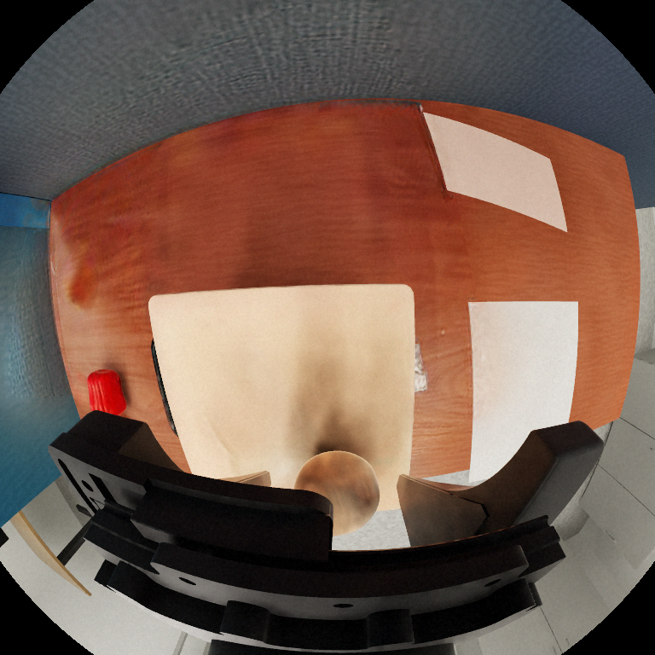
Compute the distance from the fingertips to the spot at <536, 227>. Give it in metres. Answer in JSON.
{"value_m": 0.296}
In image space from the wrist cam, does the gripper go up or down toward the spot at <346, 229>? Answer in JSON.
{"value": "up"}
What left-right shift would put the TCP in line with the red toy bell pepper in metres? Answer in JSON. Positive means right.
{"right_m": -0.256}
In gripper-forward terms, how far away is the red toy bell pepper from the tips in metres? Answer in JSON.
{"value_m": 0.085}
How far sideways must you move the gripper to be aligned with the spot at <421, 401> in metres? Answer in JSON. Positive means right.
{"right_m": 0.085}
